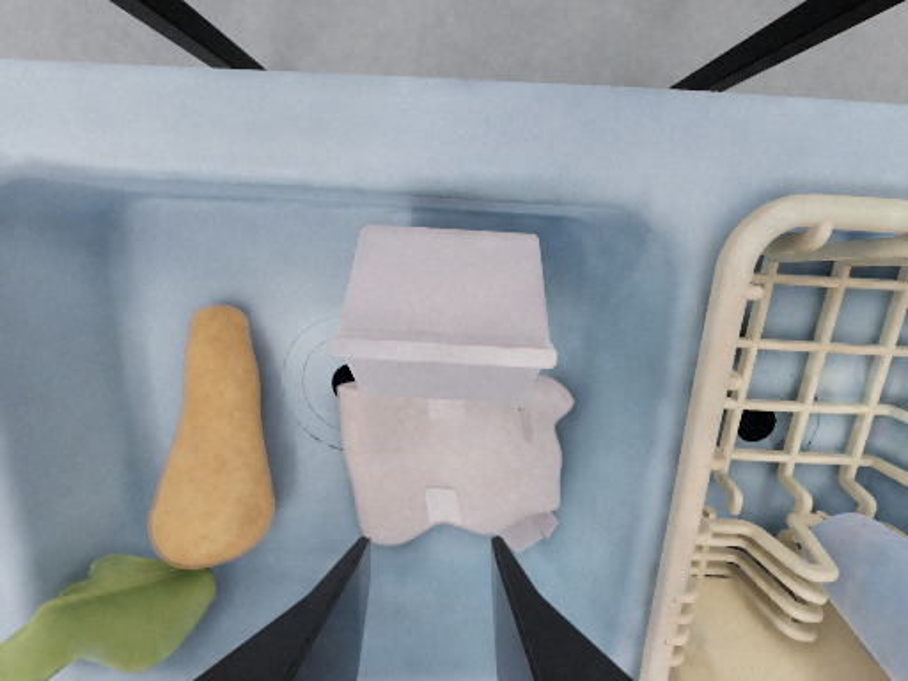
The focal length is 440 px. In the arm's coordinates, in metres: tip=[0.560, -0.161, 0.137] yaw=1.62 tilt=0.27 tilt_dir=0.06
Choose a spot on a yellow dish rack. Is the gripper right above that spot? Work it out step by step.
Yellow dish rack: at (692, 625)
Going straight down, the gripper lands at: (438, 442)
Offset right in the picture ≈ 0.099 m
Offset up in the picture ≈ -0.065 m
Picture right, in the arm's axes = (cos(yaw), sin(yaw)) = (cos(1.62), sin(1.62)) = (-0.049, 0.999)
Picture up, in the arm's axes = (-sin(yaw), cos(yaw)) = (-0.999, -0.049)
Move = offset right × picture right + offset up × picture up = 0.099 × (-0.049, 0.999) + (-0.065) × (-0.999, -0.049) = (0.060, 0.102) m
Goal = tip + move = (0.560, -0.161) + (0.060, 0.102) = (0.620, -0.059) m
Length of the move = √(0.060² + 0.102²) = 0.118 m
Lined up (within 0.02 m)? 0.118 ≥ 0.02, so no
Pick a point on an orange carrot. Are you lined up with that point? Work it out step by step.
Orange carrot: at (231, 516)
Going straight down, the gripper lands at: (438, 442)
Offset right in the picture ≈ -0.077 m
Offset up in the picture ≈ -0.020 m
Picture right, in the arm's axes = (cos(yaw), sin(yaw)) = (cos(1.62), sin(1.62)) = (-0.049, 0.999)
Picture up, in the arm's axes = (-sin(yaw), cos(yaw)) = (-0.999, -0.049)
Move = offset right × picture right + offset up × picture up = -0.077 × (-0.049, 0.999) + (-0.020) × (-0.999, -0.049) = (0.024, -0.076) m
Goal = tip + move = (0.560, -0.161) + (0.024, -0.076) = (0.584, -0.237) m
Length of the move = √(0.024² + (-0.076)²) = 0.080 m
Lined up (within 0.02 m)? 0.080 ≥ 0.02, so no
